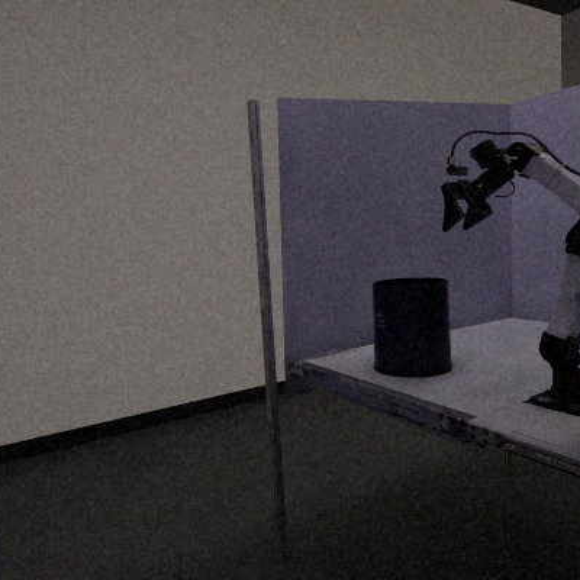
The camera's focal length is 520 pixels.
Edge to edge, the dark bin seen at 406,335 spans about 0.7ft.
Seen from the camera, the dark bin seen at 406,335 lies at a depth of 4.8ft.
